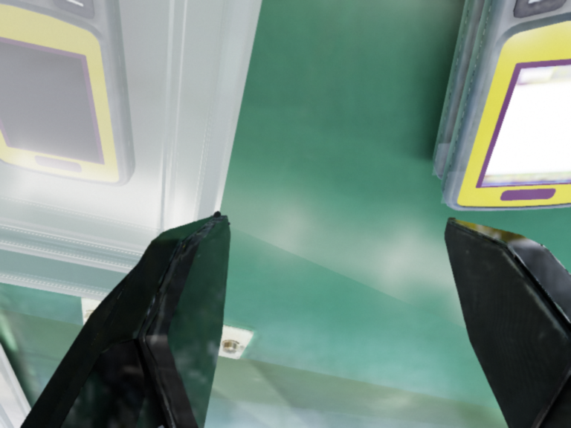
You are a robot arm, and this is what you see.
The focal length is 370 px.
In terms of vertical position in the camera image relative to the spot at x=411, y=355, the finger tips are further up.
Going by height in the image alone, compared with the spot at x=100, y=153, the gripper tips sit lower.
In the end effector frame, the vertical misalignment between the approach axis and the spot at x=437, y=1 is 5 centimeters up.
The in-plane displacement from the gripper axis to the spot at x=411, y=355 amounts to 7 centimeters right and 16 centimeters down.
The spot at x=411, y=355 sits 19 centimeters from the gripper's fingertips.
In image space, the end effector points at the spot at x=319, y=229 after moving down.
